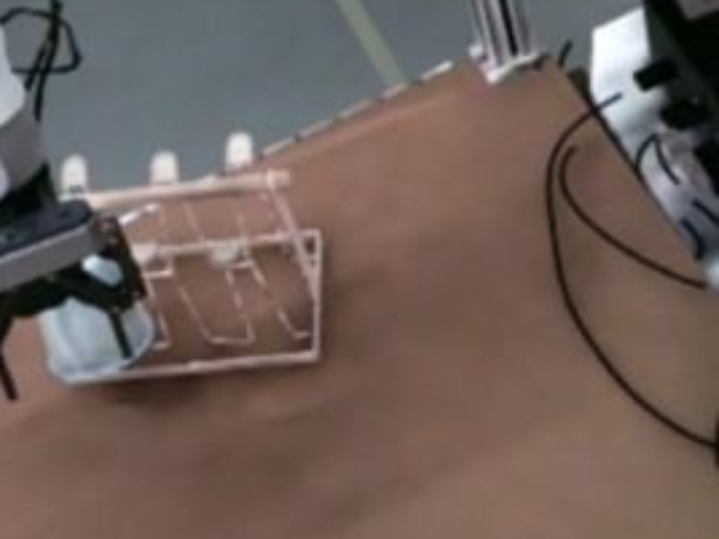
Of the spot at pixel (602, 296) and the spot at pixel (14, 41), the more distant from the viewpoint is the spot at pixel (14, 41).
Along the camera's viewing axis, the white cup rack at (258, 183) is 5 feet out.
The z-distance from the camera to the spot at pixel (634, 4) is 9 feet.
